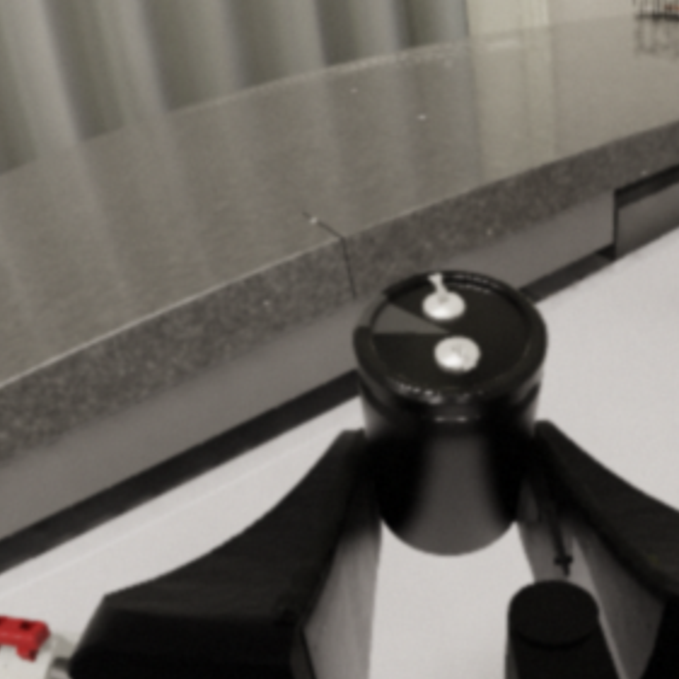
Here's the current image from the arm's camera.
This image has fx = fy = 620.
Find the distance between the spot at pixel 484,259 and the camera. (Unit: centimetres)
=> 36 centimetres
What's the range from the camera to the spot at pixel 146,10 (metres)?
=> 0.69 metres
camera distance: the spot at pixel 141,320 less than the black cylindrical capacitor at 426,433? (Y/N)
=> N
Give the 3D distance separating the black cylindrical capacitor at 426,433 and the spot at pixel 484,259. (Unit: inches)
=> 12 inches
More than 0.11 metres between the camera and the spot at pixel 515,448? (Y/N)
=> N
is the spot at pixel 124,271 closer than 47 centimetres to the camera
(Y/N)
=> Y
